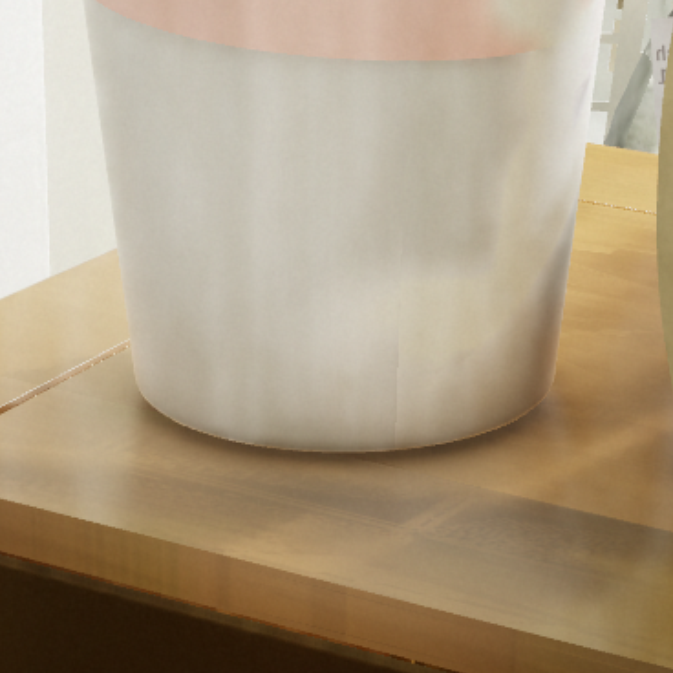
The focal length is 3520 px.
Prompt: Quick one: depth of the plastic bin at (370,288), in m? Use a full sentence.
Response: From the look of it, the plastic bin at (370,288) is 1.23 meters from the camera.

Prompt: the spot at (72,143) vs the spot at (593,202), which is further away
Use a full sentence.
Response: Comparing the spot at (593,202) and the spot at (72,143), the more distant object is the spot at (72,143).

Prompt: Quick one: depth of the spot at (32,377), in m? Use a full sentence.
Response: The camera depth at the spot at (32,377) is 1.33 meters.

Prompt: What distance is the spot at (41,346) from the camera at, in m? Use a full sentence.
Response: The estimated depth of the spot at (41,346) from the camera is 1.37 meters.

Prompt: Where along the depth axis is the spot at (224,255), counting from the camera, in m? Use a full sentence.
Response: The camera depth at the spot at (224,255) is 1.23 meters.

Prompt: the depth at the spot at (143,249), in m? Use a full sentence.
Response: The estimated depth of the spot at (143,249) from the camera is 1.26 meters.

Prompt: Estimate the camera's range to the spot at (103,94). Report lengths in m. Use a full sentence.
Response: The camera is separated from the spot at (103,94) by 1.26 meters.

